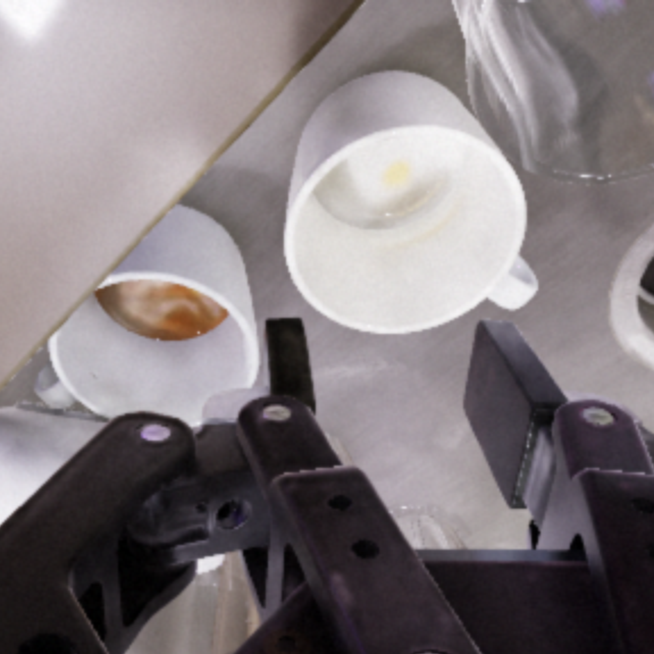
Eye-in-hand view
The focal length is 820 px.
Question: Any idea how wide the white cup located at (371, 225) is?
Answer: About 8 cm.

